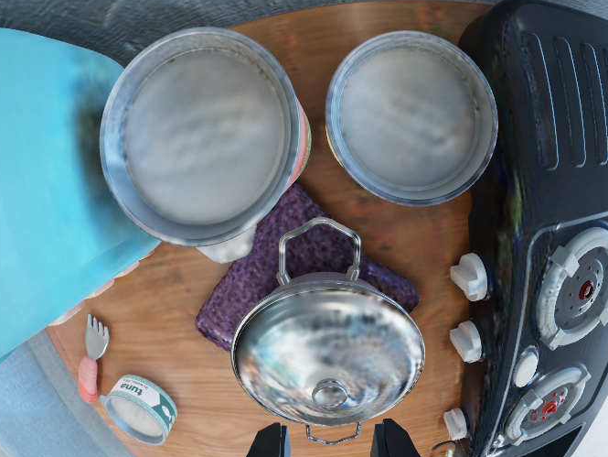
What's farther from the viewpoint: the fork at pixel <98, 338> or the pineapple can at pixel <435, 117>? fork
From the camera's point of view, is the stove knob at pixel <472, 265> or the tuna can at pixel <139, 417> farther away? tuna can
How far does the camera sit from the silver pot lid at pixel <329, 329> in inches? 4.7
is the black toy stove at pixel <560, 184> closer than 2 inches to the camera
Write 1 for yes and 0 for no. 0
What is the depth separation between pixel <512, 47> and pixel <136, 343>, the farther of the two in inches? 4.2
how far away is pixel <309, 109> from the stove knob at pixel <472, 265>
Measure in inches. 4.8
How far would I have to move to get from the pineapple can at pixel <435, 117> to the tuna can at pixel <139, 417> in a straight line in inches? 12.0
